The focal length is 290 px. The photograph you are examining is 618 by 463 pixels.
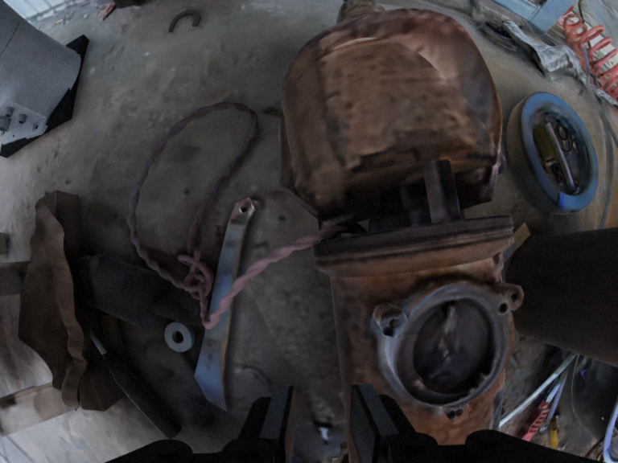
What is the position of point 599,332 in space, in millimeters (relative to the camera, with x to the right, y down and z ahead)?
(229, 80, 132)

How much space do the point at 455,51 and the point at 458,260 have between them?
11.5cm

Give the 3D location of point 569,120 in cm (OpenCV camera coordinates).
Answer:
(36.1, -15.5, 25.9)

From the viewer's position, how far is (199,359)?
0.877ft

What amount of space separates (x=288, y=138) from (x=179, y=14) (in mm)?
336

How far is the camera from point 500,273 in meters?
0.150

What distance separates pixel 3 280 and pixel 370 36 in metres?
0.420

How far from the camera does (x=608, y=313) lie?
0.405ft

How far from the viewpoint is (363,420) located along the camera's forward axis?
0.073 metres

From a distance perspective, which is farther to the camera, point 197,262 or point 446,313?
point 197,262

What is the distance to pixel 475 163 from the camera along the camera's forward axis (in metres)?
0.147

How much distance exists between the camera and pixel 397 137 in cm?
13.7

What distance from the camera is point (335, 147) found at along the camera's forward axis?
152 mm

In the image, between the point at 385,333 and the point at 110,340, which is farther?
the point at 110,340

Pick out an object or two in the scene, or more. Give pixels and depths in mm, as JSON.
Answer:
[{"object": "crumpled brown sheet", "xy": [63, 349], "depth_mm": 207}, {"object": "pink rope", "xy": [255, 268], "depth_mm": 174}, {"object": "bent flat metal bar", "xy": [217, 340], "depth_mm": 269}, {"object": "long dark brown bar", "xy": [133, 387], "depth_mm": 241}, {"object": "blue ring dish", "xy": [529, 112], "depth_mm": 254}]

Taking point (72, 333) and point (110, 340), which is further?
point (110, 340)

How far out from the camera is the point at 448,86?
0.442ft

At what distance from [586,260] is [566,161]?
0.200 metres
